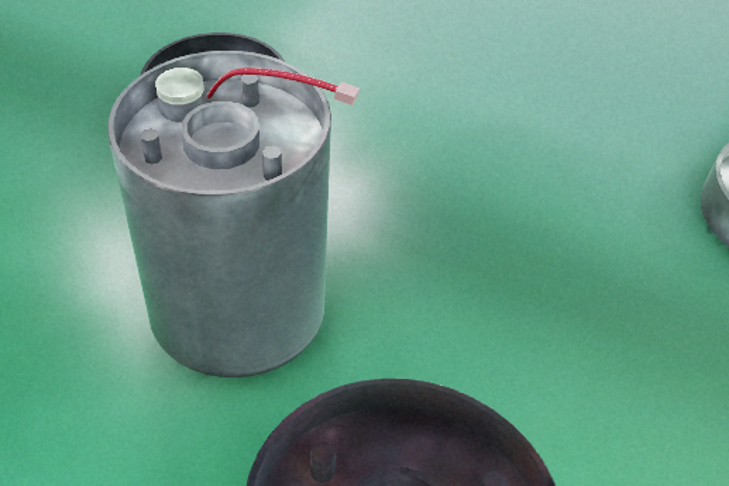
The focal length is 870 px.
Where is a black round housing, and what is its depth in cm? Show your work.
Position in the image: (209, 127)
Edges: (191, 370), (242, 51)
Apparent size = √((242 - 191)² + (370 - 51)²) = 323 px
Actual size ≈ 9.7 cm
Depth = focal length · actual size / apparent size = 870 · 9.7 / 323 = 26.1 cm
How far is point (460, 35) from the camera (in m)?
0.384
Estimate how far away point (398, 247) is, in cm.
30.9
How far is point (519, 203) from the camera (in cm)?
32.0
